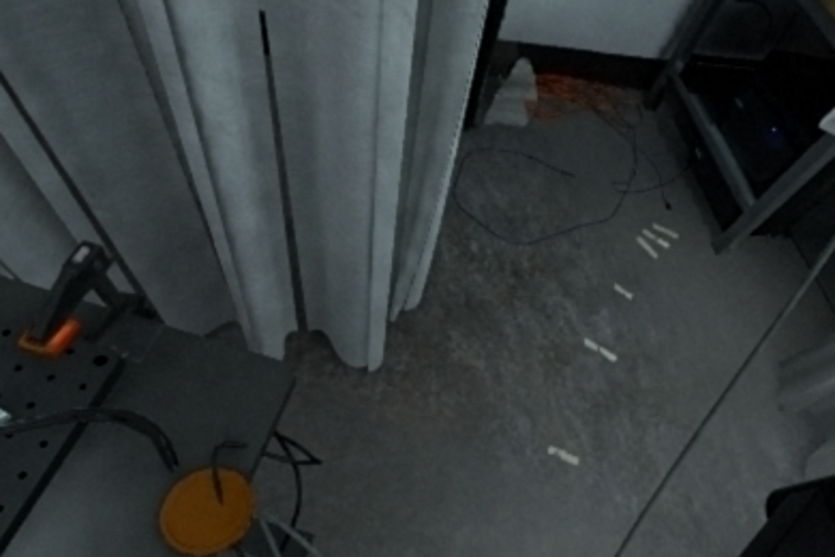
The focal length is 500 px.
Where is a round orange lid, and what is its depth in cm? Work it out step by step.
Position in the image: (213, 532)
Opposite edges: (207, 469), (207, 554)
Size in pixels = 554 - 469 = 85 px
Physical size ≈ 6.7 cm
Depth = focal length · physical size / size in pixels = 500 · 6.7 / 85 = 39.4 cm
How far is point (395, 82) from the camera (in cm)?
64.6
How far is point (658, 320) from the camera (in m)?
1.75
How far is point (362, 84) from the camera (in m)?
0.64
